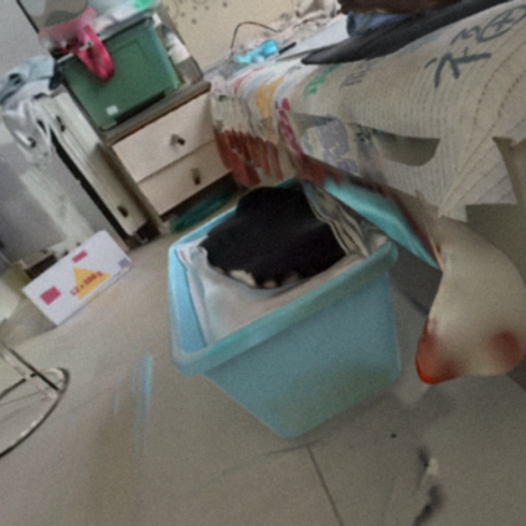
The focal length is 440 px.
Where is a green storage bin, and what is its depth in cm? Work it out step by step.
Location: (132, 51)
Opposite edges: (75, 101), (166, 54)
Apparent size = sqrt((166 - 75)**2 + (101 - 54)**2) = 102 px
Real size ~ 41.5 cm
Distance = focal length * real size / apparent size = 440 * 41.5 / 102 = 179.0 cm
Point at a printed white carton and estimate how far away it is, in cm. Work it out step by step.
Location: (77, 272)
Opposite edges: (38, 308), (115, 243)
Apparent size = sqrt((115 - 38)**2 + (308 - 243)**2) = 101 px
Real size ~ 36.1 cm
Distance = focal length * real size / apparent size = 440 * 36.1 / 101 = 157.3 cm
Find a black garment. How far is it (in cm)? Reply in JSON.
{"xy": [289, 242], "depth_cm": 69.6}
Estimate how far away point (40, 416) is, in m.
1.08
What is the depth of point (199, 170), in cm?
179.4
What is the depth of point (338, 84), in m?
0.58
